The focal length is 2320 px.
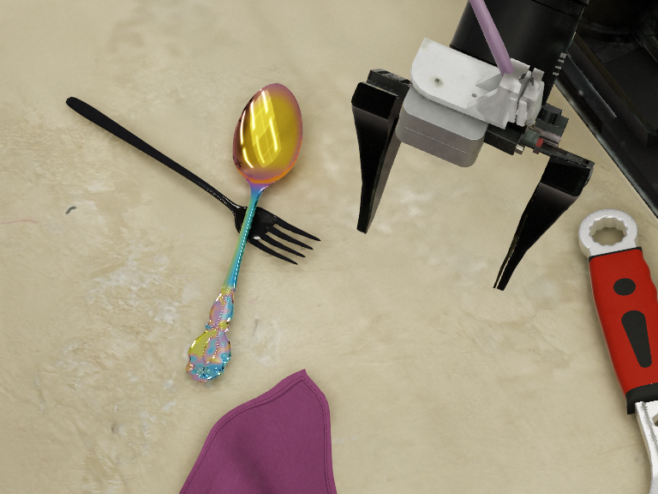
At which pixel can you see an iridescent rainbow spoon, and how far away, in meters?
[258,129], 1.419 meters

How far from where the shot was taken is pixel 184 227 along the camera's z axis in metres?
1.40

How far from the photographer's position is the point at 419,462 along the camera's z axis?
4.237 feet

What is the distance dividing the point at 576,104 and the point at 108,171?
0.30 m

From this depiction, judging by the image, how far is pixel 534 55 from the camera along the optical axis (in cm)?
116.2

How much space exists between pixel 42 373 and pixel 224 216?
5.91 inches

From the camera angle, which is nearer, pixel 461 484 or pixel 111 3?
pixel 461 484

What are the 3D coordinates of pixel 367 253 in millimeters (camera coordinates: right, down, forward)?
(23, 4, 1379)

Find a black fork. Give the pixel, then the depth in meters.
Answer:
[76, 106], 1.454 meters

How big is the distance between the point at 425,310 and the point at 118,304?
181 mm

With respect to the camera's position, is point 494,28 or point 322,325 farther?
point 322,325

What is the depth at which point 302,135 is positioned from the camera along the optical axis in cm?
140.6

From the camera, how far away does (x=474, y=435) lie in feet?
4.27

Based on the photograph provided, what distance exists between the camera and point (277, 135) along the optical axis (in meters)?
1.42

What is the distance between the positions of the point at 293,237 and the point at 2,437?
0.697 feet

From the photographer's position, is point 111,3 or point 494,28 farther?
point 111,3

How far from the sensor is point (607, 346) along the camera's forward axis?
4.322 feet

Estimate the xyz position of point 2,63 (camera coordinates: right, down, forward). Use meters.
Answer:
(-0.208, -0.117, 1.483)

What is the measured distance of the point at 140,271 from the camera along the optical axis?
1.38 m
